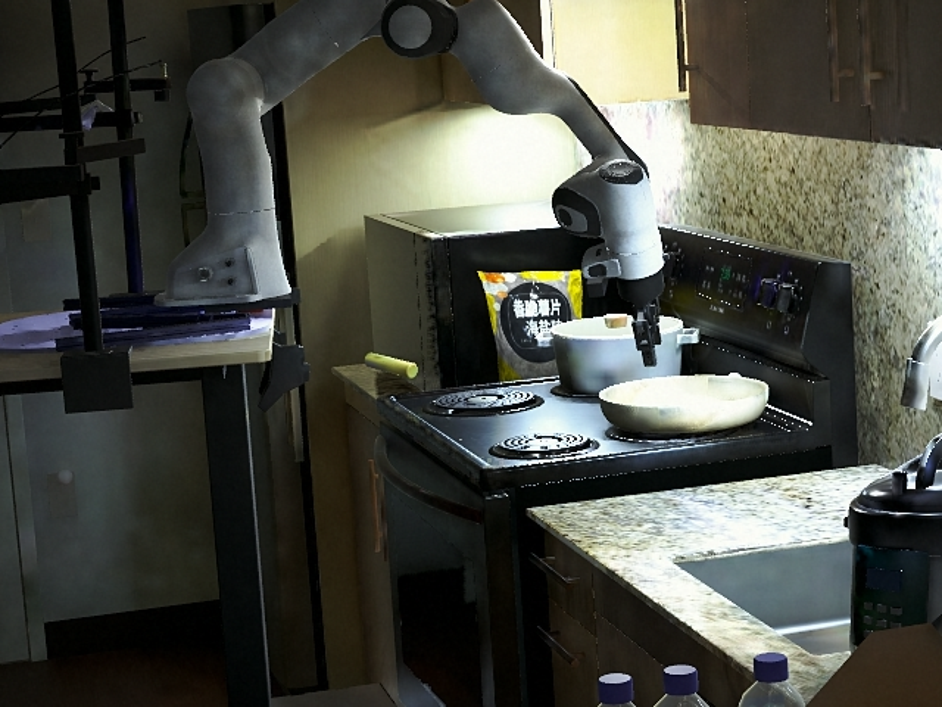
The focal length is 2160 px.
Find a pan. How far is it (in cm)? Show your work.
Pixel: (660, 398)
Opposite edges: (600, 408), (768, 400)
Size in the image = √((768 - 600)² + (408 - 400)²) = 168 px
Real size ≈ 27.9 cm
Depth = focal length × real size / size in the image = 2160 × 27.9 / 168 = 358.7 cm
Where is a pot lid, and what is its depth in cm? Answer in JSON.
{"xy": [613, 321], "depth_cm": 401.5}
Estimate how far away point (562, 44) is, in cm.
415.1
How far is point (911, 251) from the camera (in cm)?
338.5
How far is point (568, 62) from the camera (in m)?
4.159
